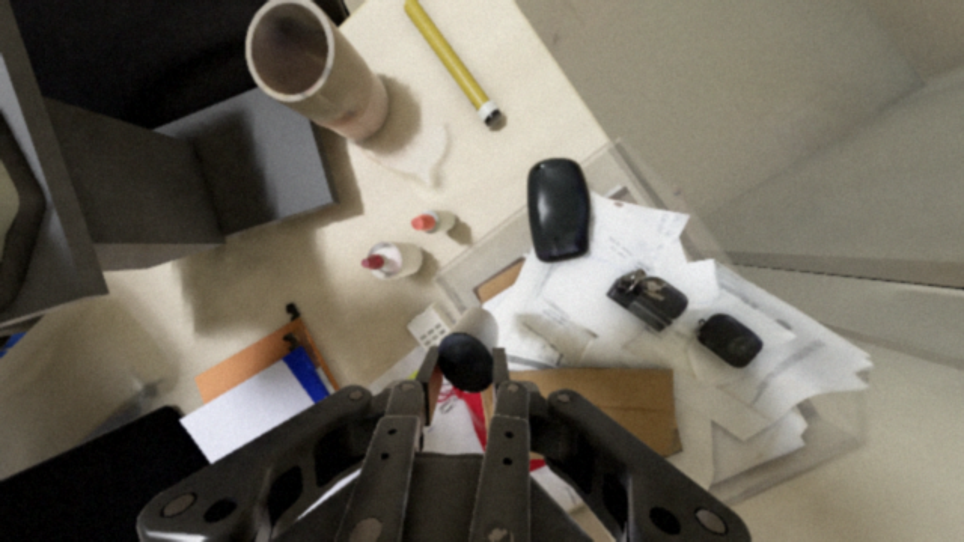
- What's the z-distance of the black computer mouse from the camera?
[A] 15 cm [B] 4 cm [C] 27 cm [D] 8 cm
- [C] 27 cm
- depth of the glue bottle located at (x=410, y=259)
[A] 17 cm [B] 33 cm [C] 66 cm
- [B] 33 cm
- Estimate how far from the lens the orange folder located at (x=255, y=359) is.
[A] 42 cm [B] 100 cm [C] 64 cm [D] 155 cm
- [A] 42 cm
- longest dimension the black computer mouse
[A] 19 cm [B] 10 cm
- [B] 10 cm
